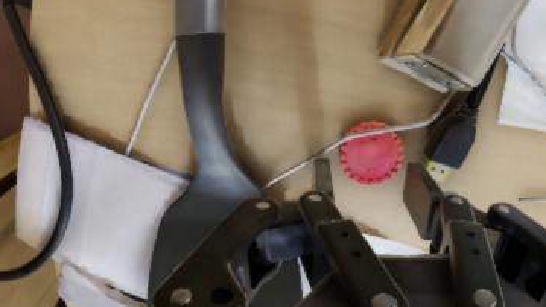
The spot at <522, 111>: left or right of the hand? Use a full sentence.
From the hand's current position, the spot at <522, 111> is to the right.

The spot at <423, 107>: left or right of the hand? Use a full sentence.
From the hand's current position, the spot at <423, 107> is to the right.

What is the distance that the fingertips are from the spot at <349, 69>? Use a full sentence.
The spot at <349, 69> lies roughly 5.2 centimetres from the fingertips.

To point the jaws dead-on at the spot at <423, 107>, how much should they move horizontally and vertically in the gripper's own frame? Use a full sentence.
In the gripper's own frame, pointing the fingers straight at the spot at <423, 107> calls for a shift of 2.8 centimetres right and 3.3 centimetres up.

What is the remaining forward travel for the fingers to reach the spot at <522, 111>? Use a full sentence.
To be level with the spot at <522, 111>, the gripper must still advance 0.6 centimetres.

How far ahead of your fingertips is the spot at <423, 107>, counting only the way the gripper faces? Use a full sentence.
The axial distance from the jaws to the spot at <423, 107> is 0.8 centimetres.

